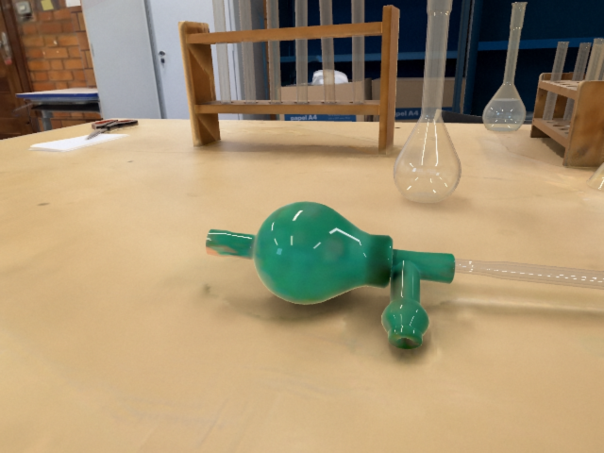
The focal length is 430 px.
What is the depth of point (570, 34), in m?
1.941
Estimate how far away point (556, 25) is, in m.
1.946
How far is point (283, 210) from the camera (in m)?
0.206
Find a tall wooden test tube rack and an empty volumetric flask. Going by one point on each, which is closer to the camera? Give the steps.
Tall wooden test tube rack: pixel (203, 99), depth ~ 62.5 cm
Empty volumetric flask: pixel (436, 172), depth ~ 33.7 cm
Compare the depths: 33.7 < 62.5
Answer: empty volumetric flask
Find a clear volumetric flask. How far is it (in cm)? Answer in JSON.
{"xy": [513, 116], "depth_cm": 63.5}
